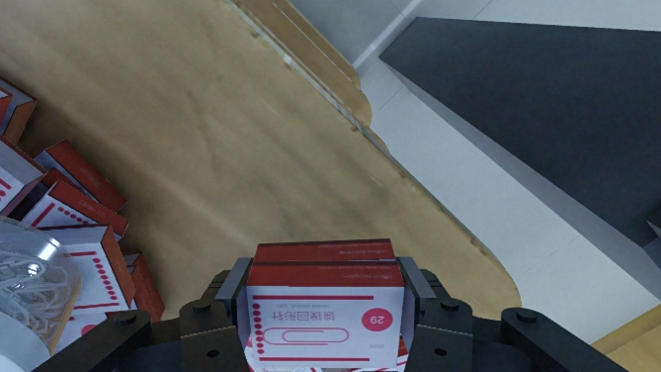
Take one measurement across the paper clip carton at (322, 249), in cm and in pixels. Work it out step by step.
Real size ≈ 5.2 cm
Edges: (256, 249), (392, 249)
Size in pixels = 392 − 256 = 136 px
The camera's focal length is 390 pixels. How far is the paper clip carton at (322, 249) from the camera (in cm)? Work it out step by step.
Distance from the camera = focal length × real size ÷ size in pixels = 390 × 5.2 ÷ 136 = 14.9 cm
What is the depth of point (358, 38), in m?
1.05
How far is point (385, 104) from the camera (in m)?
1.12
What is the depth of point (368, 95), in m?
1.11
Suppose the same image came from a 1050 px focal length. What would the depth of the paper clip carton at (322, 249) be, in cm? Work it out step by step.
Distance from the camera = focal length × real size ÷ size in pixels = 1050 × 5.2 ÷ 136 = 40.1 cm
